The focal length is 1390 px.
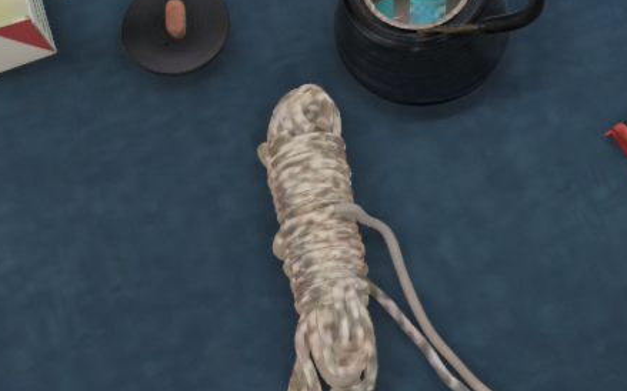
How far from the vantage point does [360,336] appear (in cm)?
67.3

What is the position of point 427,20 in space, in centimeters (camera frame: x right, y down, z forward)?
(6.3, -9.6, 76.6)

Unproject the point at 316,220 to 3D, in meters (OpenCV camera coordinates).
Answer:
(0.002, 0.012, 0.693)

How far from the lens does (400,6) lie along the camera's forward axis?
2.565 ft

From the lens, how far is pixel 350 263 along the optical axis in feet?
2.26

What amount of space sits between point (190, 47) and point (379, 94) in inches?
4.31

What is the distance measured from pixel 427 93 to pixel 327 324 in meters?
0.14

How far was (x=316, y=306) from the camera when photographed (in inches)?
27.13

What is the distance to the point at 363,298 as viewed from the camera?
69.0 centimetres

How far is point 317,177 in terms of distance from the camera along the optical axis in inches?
27.80

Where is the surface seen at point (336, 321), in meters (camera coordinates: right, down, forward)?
(0.011, 0.062, 0.682)

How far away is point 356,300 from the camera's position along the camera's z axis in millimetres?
680

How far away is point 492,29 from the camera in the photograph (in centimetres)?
70.9

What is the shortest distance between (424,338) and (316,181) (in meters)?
0.10

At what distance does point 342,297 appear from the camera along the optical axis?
0.68 metres
